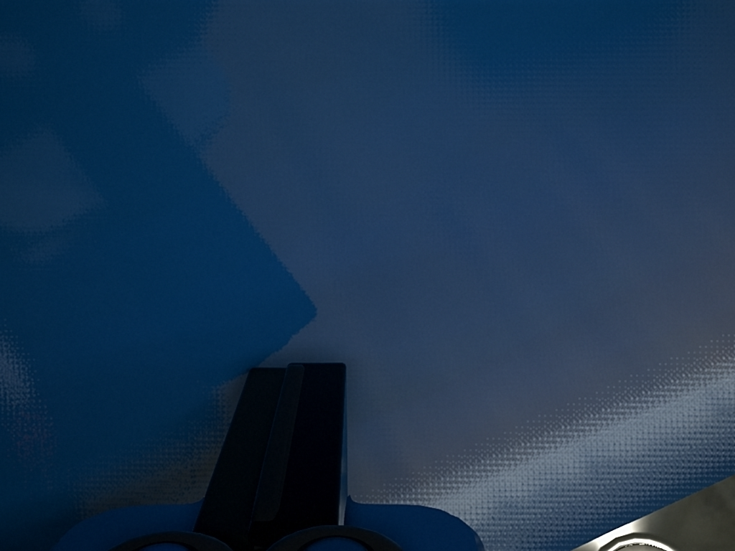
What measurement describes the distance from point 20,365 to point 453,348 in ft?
0.191

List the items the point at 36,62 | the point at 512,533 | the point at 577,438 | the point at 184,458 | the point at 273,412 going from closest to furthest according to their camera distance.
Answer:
the point at 36,62 → the point at 273,412 → the point at 184,458 → the point at 577,438 → the point at 512,533

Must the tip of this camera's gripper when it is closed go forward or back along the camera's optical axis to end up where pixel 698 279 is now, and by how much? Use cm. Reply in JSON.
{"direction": "forward", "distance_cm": 3.1}

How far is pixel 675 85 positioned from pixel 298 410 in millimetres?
56

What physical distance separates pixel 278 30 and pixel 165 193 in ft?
0.060

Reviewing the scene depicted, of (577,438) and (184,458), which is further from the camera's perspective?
(577,438)

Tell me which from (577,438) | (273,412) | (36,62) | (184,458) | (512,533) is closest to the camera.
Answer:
(36,62)

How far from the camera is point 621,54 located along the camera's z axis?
0.089 meters

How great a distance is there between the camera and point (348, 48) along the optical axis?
0.073 metres

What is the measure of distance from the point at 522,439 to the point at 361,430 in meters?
0.041

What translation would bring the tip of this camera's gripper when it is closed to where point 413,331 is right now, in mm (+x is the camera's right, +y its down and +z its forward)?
(14, -13, 7)

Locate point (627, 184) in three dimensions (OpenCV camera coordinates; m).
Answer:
(0.033, -0.012, 0.107)

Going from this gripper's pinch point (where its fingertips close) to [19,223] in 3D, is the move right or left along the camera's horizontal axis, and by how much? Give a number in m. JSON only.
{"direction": "left", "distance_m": 0.022}

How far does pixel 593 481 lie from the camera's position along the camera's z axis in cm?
18.8

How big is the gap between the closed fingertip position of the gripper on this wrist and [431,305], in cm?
2.4

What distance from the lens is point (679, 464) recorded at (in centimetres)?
20.6

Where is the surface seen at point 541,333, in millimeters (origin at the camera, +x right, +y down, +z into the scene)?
(26, 9, 127)

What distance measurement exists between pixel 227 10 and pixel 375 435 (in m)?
0.078

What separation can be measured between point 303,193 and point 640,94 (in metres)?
0.041

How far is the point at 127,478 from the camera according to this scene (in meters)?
0.108

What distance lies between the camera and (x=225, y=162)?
0.251 ft

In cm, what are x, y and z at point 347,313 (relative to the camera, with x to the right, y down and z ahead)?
(-0.2, 0.5, 10.2)

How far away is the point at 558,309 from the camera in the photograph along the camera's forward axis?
0.404 feet

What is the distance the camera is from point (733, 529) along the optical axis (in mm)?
952

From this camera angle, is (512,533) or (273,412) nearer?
(273,412)

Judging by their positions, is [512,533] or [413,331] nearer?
[413,331]

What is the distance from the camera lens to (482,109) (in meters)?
0.086
